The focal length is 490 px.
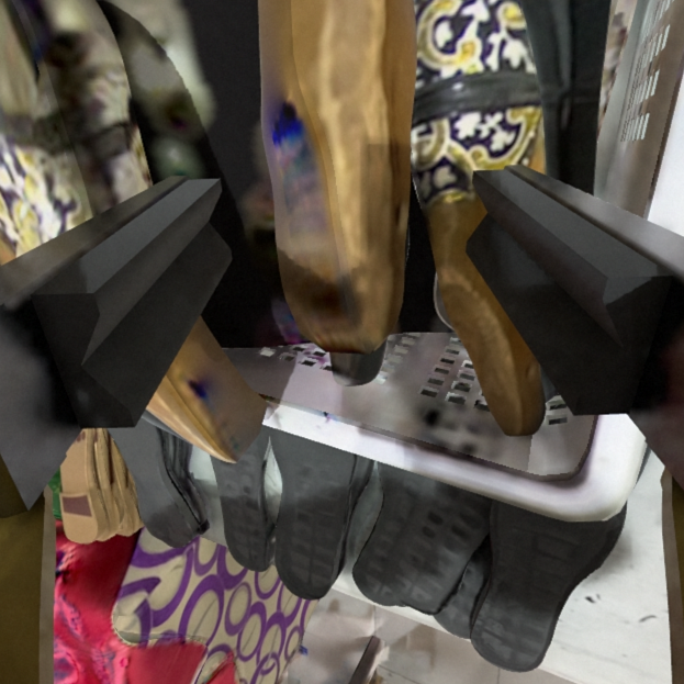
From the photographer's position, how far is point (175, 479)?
1.736 ft

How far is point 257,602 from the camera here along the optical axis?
1.015m

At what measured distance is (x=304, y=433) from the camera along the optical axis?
10.03 inches

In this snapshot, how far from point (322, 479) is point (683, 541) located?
386mm

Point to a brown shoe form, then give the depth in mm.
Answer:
(314, 44), 110 mm

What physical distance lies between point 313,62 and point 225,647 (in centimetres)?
105.4

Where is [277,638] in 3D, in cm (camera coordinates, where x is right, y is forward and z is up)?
(-14.7, 111.0, -67.2)

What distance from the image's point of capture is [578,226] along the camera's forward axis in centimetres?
7.3

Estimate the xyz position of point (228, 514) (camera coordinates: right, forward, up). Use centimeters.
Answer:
(-11.9, 51.6, -18.2)

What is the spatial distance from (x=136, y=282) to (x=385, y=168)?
7.4cm

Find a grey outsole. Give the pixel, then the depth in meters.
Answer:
(329, 473), 0.415 meters

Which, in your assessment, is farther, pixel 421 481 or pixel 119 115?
pixel 421 481

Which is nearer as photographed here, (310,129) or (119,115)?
(310,129)

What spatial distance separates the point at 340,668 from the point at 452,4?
1957 millimetres

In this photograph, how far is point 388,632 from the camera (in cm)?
151.5

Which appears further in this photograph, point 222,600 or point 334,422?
point 222,600

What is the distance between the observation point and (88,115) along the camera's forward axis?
0.452 ft

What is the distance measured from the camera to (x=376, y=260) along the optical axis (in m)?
0.121

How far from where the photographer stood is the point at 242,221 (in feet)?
0.816

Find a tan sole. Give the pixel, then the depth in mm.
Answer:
[77, 468], 546 mm
